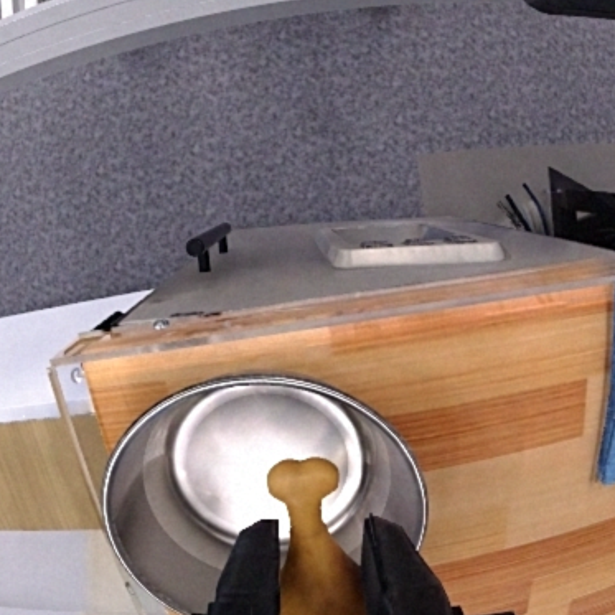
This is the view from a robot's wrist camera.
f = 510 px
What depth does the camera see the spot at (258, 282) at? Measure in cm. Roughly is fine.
Seen from the camera, the spot at (258, 282) lies at a depth of 29cm.

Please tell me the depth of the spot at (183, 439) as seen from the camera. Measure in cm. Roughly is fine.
The camera is separated from the spot at (183, 439) by 21cm.

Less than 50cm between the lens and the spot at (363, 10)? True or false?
false

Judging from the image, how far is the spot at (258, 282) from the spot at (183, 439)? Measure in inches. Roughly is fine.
The 3D distance between the spot at (258, 282) and the spot at (183, 439) comes to 4in.

